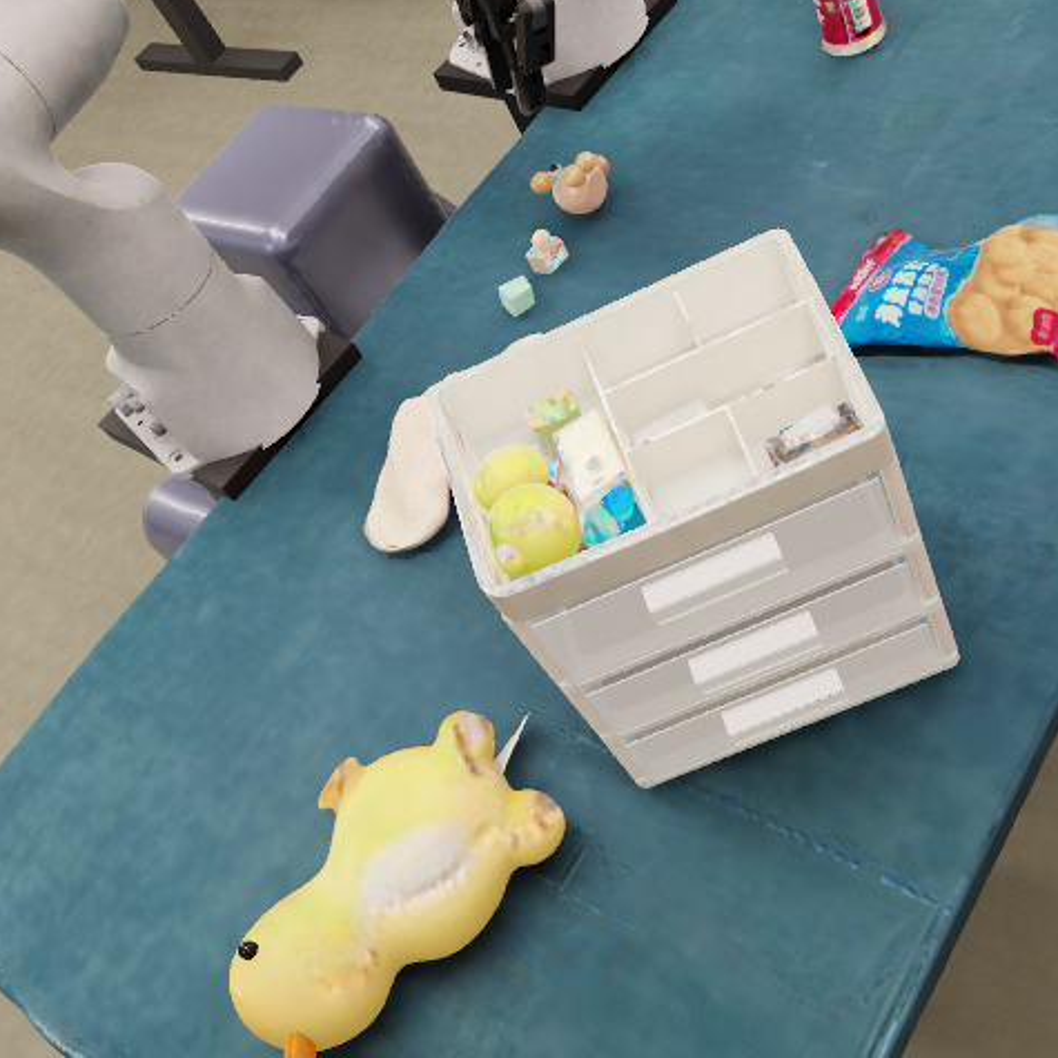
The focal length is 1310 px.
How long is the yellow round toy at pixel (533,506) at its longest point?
I'd put the yellow round toy at pixel (533,506) at 6.5 cm.
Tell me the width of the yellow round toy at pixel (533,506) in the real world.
3.8 cm wide.
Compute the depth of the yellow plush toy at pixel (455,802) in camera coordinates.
I'd say 74.2 cm.
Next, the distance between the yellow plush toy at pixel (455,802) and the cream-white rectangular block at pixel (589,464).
That's roughly 22.0 cm.
